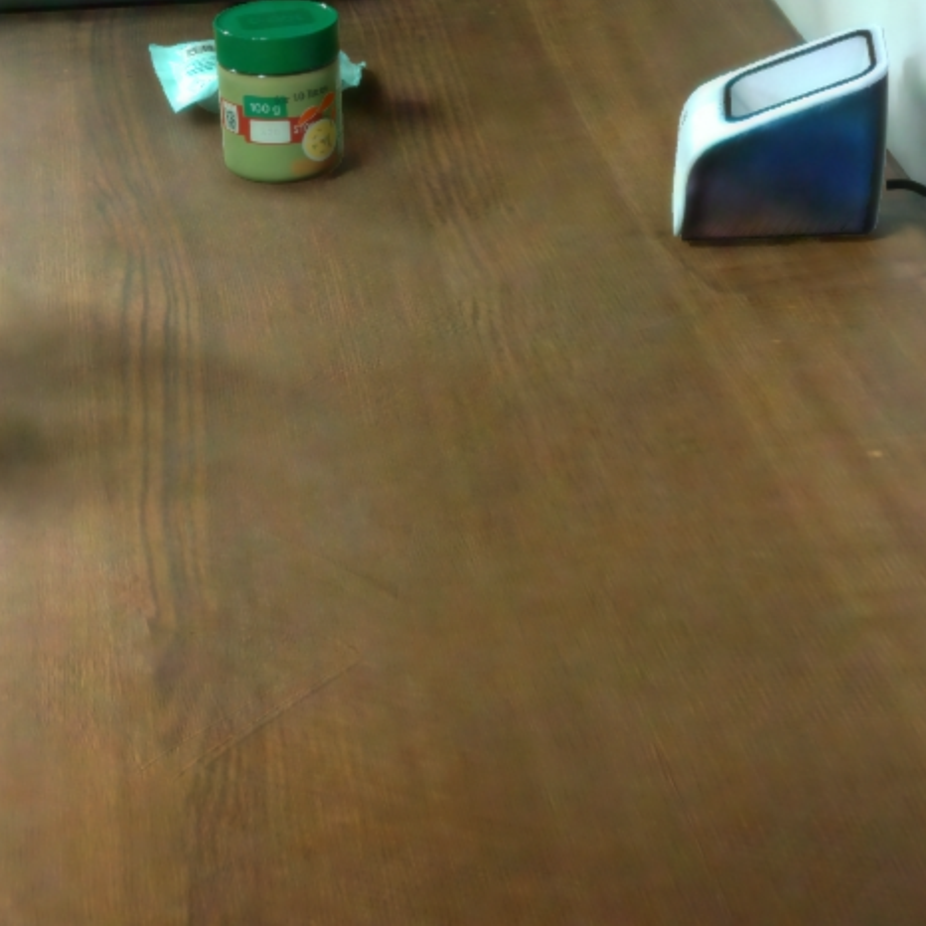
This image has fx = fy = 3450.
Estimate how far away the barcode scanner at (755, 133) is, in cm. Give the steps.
Actual span ~ 10.8 cm
Edges: (678, 135), (888, 130)
Span in pixels = sqrt((888 - 678)**2 + (135 - 130)**2) = 210 px
Depth = focal length * actual span / span in pixels = 3450 * 10.8 / 210 = 177.4 cm
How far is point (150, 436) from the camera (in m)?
1.553
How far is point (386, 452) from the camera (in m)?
1.522
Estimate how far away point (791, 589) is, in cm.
138.1
